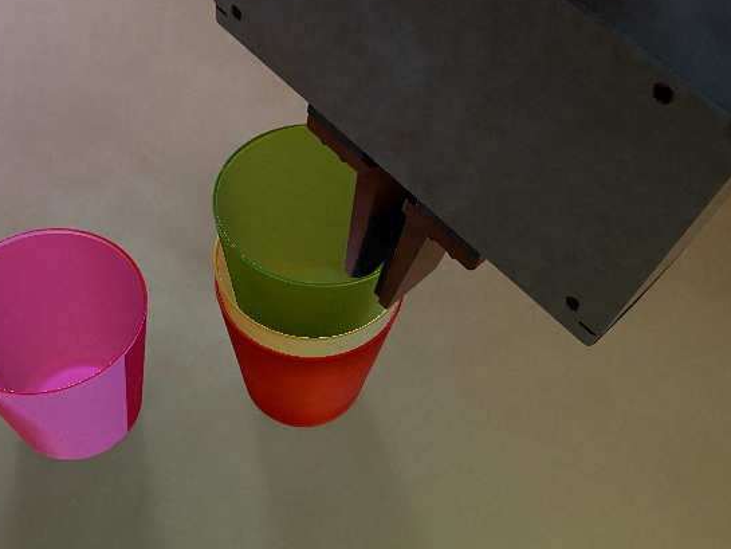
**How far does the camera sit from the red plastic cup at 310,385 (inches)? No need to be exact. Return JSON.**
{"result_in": 14}

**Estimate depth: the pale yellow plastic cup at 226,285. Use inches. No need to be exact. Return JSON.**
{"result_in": 14}

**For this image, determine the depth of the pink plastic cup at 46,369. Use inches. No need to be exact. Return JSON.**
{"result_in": 17}

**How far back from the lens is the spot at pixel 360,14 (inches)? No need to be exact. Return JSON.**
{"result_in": 9}

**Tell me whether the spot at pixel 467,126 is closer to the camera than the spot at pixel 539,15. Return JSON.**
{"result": false}

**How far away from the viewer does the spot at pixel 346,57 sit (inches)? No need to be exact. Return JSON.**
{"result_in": 9}

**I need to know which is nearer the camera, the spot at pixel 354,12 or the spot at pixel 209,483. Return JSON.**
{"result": "spot at pixel 354,12"}

